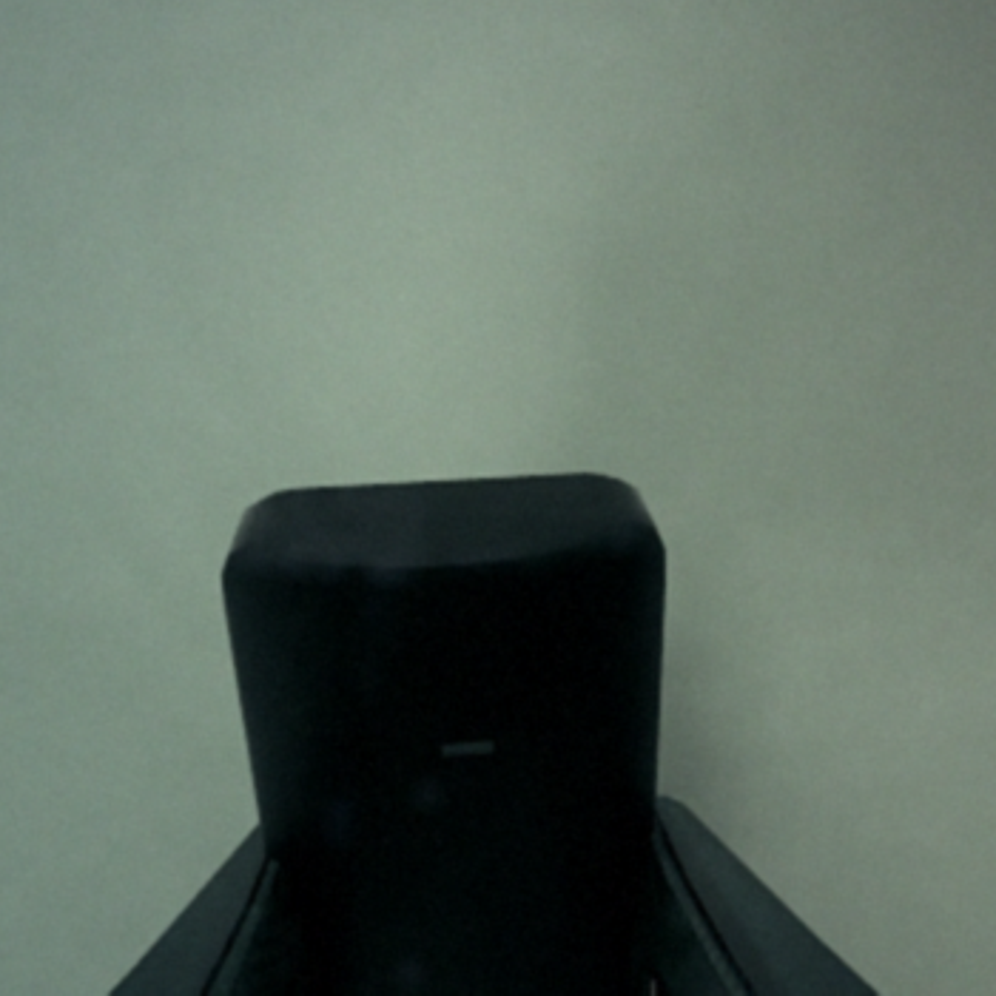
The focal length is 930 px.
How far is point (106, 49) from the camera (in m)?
0.148
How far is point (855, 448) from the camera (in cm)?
17.3
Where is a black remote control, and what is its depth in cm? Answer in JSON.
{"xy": [402, 633], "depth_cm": 6.9}
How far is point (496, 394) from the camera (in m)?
0.163
